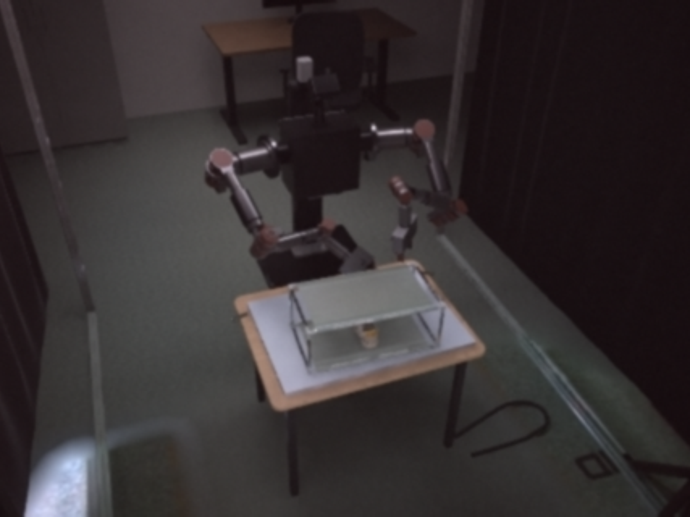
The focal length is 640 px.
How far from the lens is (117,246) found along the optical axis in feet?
12.353

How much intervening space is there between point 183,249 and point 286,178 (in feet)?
4.441

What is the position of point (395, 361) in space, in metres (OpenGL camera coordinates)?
(0.174, -0.356, -2.213)

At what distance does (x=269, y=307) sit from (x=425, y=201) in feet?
2.351

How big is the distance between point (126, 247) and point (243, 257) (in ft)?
2.306

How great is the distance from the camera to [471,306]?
11.046 ft

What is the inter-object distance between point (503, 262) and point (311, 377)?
1.894m

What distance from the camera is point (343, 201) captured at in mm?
4229

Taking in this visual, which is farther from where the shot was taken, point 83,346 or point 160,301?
point 160,301

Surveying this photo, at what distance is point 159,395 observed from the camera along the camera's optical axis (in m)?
2.832

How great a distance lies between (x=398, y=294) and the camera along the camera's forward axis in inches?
87.12

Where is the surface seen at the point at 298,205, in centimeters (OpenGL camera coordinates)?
(-21.7, 24.4, -295.8)

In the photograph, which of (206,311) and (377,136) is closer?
(377,136)

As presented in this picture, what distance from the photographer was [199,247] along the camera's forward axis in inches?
148.19

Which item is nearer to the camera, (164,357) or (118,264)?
(164,357)

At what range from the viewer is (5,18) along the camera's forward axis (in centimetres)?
237.5

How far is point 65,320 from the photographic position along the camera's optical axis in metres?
3.224
